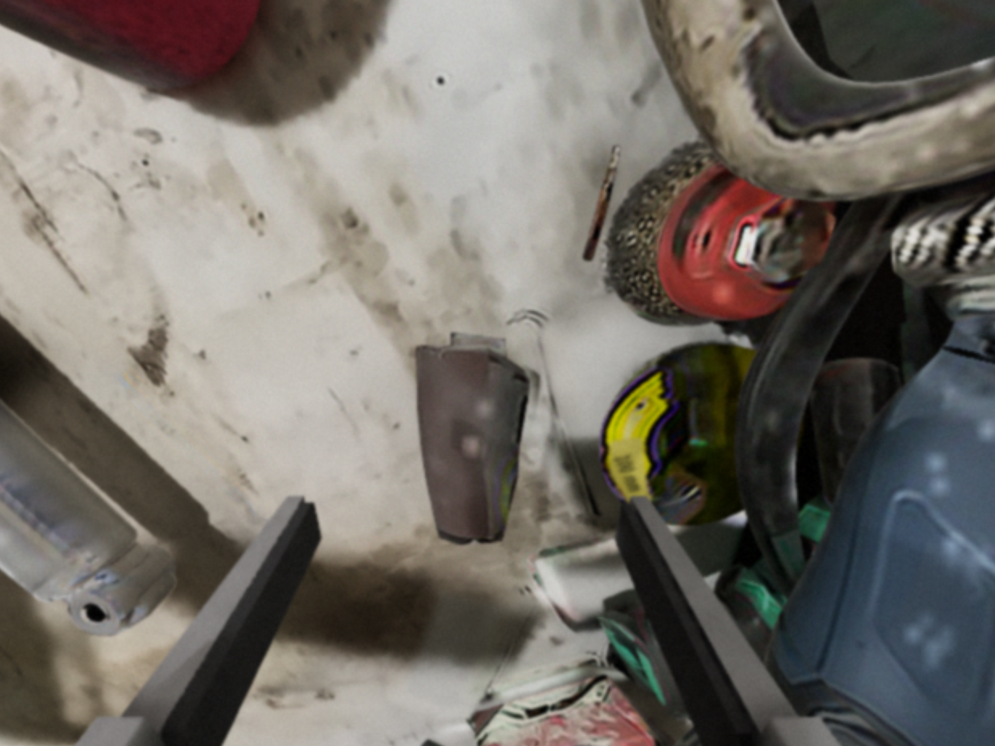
Confirm or deny: the brown sanding block near <462, 464> is wider than 0.02 m. Return a boolean.
True
What's the physical length of the brown sanding block near <462, 464>? A rough figure will do.
Best guess, 0.11 m.
